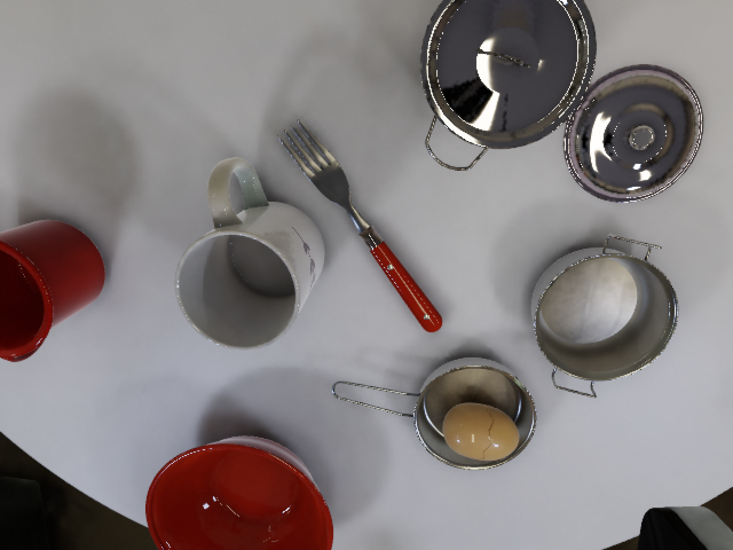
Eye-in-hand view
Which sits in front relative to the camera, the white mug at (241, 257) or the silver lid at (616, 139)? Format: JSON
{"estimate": "silver lid"}
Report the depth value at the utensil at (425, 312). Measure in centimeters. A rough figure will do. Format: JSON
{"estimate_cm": 41}
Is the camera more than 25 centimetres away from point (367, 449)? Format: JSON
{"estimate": true}
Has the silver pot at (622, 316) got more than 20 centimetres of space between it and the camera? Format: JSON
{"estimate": true}
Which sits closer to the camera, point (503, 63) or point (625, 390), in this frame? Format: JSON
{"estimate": "point (503, 63)"}
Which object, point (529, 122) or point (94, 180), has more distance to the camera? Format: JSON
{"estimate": "point (94, 180)"}
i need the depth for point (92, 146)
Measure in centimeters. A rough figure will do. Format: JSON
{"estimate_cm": 40}
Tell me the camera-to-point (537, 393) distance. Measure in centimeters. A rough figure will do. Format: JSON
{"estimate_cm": 44}
